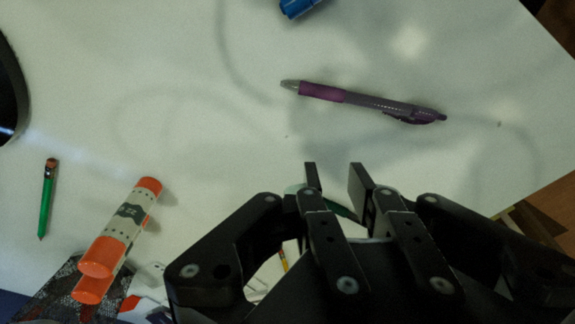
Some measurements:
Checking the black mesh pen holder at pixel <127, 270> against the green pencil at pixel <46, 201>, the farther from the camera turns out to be the black mesh pen holder.
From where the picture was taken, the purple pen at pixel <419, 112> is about 21.6 cm away.
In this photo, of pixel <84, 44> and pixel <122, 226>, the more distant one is pixel <122, 226>.
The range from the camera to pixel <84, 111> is 24.4 cm.
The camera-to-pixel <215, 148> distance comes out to 26.2 cm.
